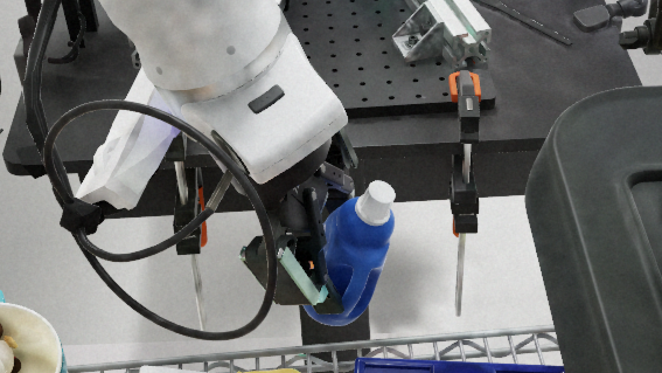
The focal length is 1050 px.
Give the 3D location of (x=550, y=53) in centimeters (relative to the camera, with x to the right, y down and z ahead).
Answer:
(22.2, -13.5, 105.4)

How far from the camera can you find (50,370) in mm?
807

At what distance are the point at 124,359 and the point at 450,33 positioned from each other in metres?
0.999

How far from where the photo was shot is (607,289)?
45.8 cm

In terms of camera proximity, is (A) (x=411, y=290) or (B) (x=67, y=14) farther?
(A) (x=411, y=290)

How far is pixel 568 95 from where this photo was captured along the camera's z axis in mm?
999

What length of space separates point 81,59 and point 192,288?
2.850 ft

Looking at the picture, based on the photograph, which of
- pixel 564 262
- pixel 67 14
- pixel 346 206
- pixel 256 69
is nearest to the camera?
pixel 564 262

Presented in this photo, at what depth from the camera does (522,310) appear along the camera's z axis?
1812mm

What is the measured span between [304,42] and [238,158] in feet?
1.622

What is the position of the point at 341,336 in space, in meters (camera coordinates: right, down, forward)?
(0.012, 0.177, 1.237)

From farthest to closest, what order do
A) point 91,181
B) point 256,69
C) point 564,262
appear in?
1. point 91,181
2. point 256,69
3. point 564,262

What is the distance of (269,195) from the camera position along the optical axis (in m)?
0.662

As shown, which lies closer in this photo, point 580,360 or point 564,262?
point 580,360

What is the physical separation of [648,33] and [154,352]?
1100 millimetres

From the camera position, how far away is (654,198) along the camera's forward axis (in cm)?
51.1

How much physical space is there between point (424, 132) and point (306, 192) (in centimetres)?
29.8

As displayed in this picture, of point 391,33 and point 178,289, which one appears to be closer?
point 391,33

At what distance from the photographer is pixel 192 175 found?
988mm

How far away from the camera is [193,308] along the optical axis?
1.849 metres

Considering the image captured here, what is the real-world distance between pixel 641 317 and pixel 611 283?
2.2 centimetres

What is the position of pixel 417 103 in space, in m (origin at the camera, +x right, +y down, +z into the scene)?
(0.081, -0.077, 0.973)

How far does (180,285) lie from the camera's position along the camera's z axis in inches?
74.43
